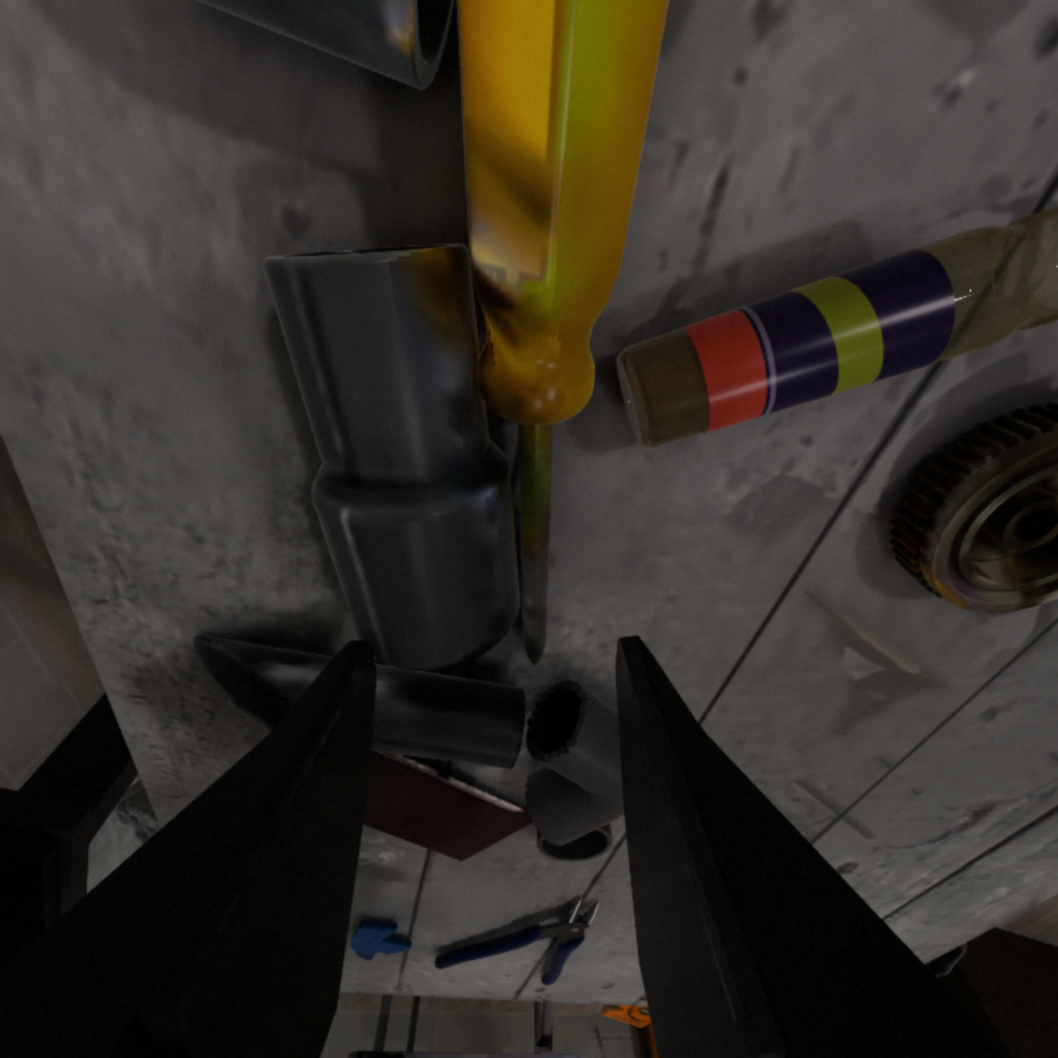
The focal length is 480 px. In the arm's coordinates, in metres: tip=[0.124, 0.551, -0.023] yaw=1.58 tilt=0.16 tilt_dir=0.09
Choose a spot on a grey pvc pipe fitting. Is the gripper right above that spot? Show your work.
Grey pvc pipe fitting: pixel (571, 718)
Going straight down, the gripper lands at: (504, 573)
Gap right in the image ≈ 0.022 m
Gap up in the image ≈ -0.064 m
Image right, in the arm's axes = (cos(yaw), sin(yaw)) = (cos(1.58), sin(1.58)) = (-0.009, 1.000)
Image up, in the arm's axes = (-sin(yaw), cos(yaw)) = (-1.000, -0.009)
Move = gap right × image right + gap up × image up = 0.022 × (-0.009, 1.000) + (-0.064) × (-1.000, -0.009) = (0.064, 0.023) m
Goal = tip + move = (0.124, 0.551) + (0.064, 0.023) = (0.188, 0.574) m
Distance to move = √(0.064² + 0.023²) = 0.068 m
Lined up (within 0.02 m)? 0.068 ≥ 0.02, so no
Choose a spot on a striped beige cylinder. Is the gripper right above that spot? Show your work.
Striped beige cylinder: pixel (988, 287)
Going straight down, the gripper lands at: (504, 573)
Gap right in the image ≈ 0.089 m
Gap up in the image ≈ 0.080 m
Image right, in the arm's axes = (cos(yaw), sin(yaw)) = (cos(1.58), sin(1.58)) = (-0.009, 1.000)
Image up, in the arm's axes = (-sin(yaw), cos(yaw)) = (-1.000, -0.009)
Move = gap right × image right + gap up × image up = 0.089 × (-0.009, 1.000) + 0.080 × (-1.000, -0.009) = (-0.081, 0.088) m
Goal = tip + move = (0.124, 0.551) + (-0.081, 0.088) = (0.043, 0.639) m
Distance to move = √((-0.081)² + 0.088²) = 0.120 m
Lined up (within 0.02 m)? 0.120 ≥ 0.02, so no
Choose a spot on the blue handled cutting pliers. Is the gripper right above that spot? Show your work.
Blue handled cutting pliers: pixel (573, 927)
Going straight down, the gripper lands at: (504, 573)
Gap right in the image ≈ 0.032 m
Gap up in the image ≈ -0.246 m
Image right, in the arm's axes = (cos(yaw), sin(yaw)) = (cos(1.58), sin(1.58)) = (-0.009, 1.000)
Image up, in the arm's axes = (-sin(yaw), cos(yaw)) = (-1.000, -0.009)
Move = gap right × image right + gap up × image up = 0.032 × (-0.009, 1.000) + (-0.246) × (-1.000, -0.009) = (0.246, 0.034) m
Goal = tip + move = (0.124, 0.551) + (0.246, 0.034) = (0.370, 0.585) m
Distance to move = √(0.246² + 0.034²) = 0.248 m
Lined up (within 0.02 m)? 0.248 ≥ 0.02, so no
